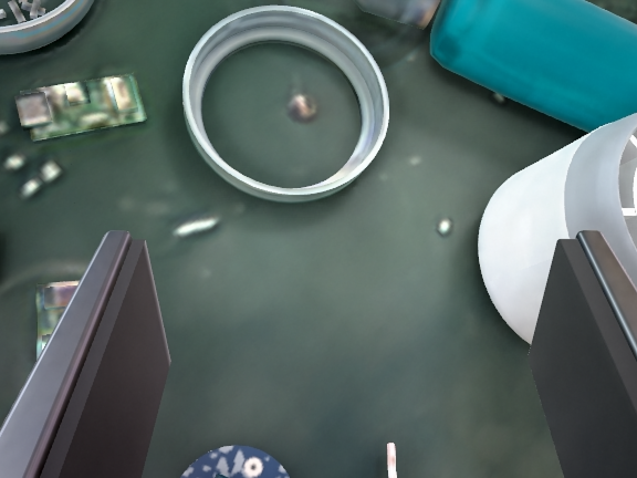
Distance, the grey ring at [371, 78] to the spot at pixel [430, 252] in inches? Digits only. 2.2
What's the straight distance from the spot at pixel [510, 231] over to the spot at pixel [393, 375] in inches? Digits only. 2.0
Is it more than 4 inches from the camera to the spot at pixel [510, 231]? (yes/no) Yes.
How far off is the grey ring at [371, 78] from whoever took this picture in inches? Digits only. 8.0
